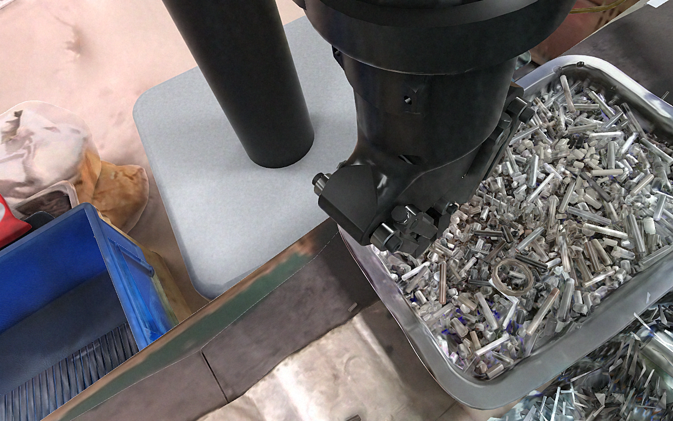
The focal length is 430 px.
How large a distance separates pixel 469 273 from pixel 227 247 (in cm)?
48.2

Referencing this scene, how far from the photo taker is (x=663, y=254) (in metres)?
0.279

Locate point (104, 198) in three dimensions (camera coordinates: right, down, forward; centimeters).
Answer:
(-54.9, -2.8, 103.0)

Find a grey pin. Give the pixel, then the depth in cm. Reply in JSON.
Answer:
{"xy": [481, 302], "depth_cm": 27.6}

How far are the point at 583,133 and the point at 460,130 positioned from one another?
0.894 ft

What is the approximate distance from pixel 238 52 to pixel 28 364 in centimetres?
58.0

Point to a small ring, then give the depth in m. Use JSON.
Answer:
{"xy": [528, 274], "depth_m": 0.281}

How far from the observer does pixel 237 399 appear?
0.291 metres

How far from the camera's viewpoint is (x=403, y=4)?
0.085 meters

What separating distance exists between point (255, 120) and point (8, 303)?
47.3cm

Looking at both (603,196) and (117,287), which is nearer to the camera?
(603,196)

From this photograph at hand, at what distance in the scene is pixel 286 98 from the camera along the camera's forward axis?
0.643m

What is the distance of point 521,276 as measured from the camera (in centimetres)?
28.2

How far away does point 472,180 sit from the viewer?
19.0cm

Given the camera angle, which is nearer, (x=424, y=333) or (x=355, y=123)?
(x=424, y=333)

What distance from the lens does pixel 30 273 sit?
0.650m

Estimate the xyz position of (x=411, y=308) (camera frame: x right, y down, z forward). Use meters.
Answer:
(0.050, 0.065, 0.288)

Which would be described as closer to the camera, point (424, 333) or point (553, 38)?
point (424, 333)

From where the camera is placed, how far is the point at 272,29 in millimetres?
552
